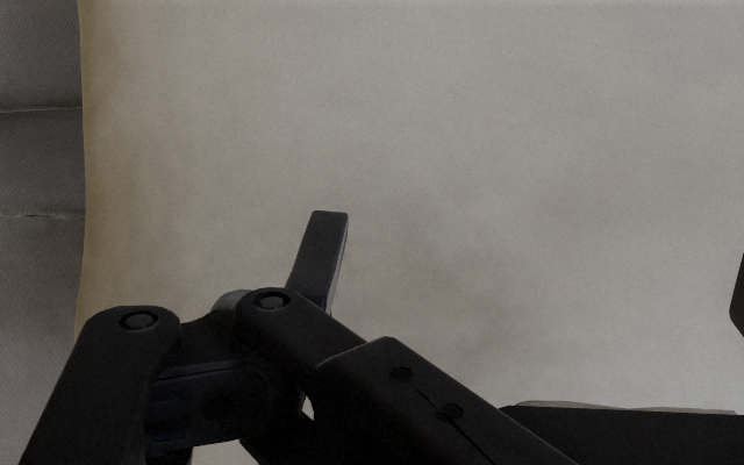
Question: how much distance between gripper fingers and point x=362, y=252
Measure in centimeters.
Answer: Approximately 6.0cm.

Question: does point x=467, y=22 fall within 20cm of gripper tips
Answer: Yes.

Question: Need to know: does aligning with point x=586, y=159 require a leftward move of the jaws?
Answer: No.

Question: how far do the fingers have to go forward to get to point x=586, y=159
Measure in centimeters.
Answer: Approximately 5.3cm.

